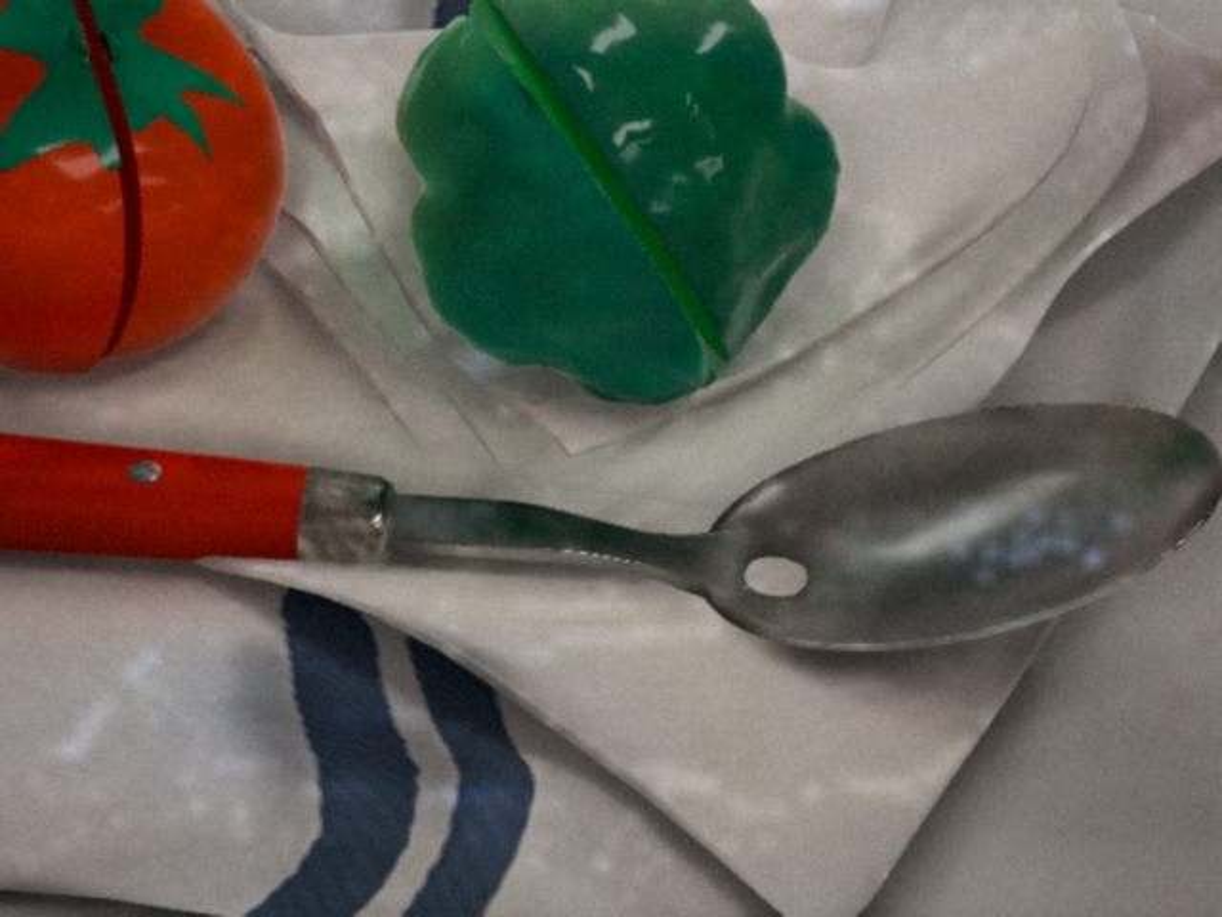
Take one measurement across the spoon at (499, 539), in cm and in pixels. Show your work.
Physical size ≈ 13.9 cm
Endpoints: (44, 552), (1206, 520)
Size in the image = √((1206 - 44)² + (552 - 520)²) = 1162 px
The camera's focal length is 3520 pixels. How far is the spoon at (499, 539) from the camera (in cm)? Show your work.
Distance = focal length × physical size / size in the image = 3520 × 13.9 / 1162 = 42.1 cm
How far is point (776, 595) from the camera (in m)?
0.427
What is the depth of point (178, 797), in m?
0.385
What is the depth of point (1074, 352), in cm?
46.6
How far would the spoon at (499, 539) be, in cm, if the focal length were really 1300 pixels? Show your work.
Distance = focal length × physical size / size in the image = 1300 × 13.9 / 1162 = 15.6 cm
